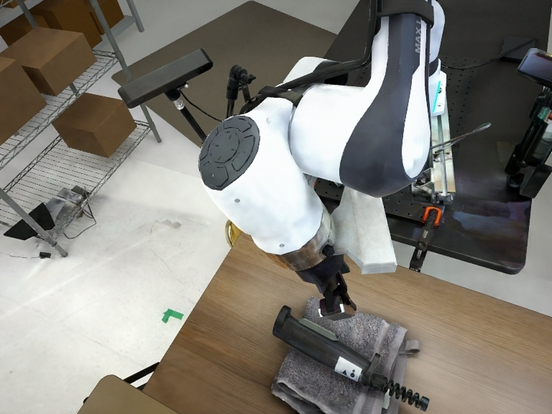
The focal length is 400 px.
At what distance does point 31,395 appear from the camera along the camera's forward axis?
1401 mm

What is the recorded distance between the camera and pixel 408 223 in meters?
0.808

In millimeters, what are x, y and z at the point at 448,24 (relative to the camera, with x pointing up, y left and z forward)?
(578, -546, 1254)

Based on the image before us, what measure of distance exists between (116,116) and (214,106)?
22.82 inches

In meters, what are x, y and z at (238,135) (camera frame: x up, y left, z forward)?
(0.062, 0.032, 0.346)

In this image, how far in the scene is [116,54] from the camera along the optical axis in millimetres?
1741

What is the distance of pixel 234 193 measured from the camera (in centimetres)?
34.3

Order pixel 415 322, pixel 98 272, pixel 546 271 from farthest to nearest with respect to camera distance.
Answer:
pixel 98 272 → pixel 546 271 → pixel 415 322

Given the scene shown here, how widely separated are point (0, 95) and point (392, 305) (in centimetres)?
147.7

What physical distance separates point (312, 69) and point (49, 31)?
4.504 ft

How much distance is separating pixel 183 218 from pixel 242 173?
60.40 inches

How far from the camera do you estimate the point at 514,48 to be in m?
1.106

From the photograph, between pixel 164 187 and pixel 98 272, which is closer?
pixel 98 272

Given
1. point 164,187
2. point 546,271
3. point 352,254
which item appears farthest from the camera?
point 164,187

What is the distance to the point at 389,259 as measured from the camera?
0.420 m

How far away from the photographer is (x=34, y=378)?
1438mm

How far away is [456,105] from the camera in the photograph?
0.995m

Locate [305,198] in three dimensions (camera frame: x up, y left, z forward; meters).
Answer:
(0.009, -0.028, 0.388)

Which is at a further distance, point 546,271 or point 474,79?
point 546,271

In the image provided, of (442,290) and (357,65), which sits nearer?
(357,65)

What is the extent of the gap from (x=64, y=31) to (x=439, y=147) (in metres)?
1.591

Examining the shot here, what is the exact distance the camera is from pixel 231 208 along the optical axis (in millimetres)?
360

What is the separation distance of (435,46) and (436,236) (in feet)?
1.247
